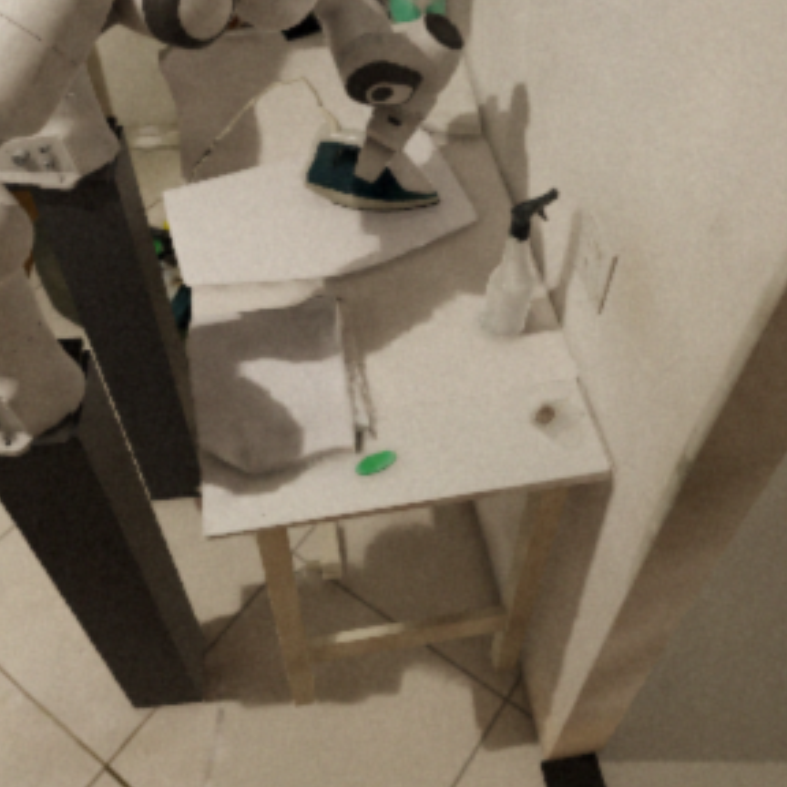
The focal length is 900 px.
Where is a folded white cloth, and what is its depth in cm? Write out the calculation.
Pixel: (293, 364)
Opposite edges: (194, 399), (355, 372)
Size in the image = √((355 − 194)² + (399 − 372)²) = 163 px
Actual size ≈ 23.3 cm
Distance = focal length × actual size ÷ size in the image = 900 × 23.3 ÷ 163 = 128.7 cm
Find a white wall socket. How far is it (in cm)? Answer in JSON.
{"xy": [594, 263], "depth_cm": 118.3}
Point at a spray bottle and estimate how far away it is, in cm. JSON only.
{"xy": [506, 277], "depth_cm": 126.8}
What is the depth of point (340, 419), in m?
1.224
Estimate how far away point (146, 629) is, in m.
1.582
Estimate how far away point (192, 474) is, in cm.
213.5
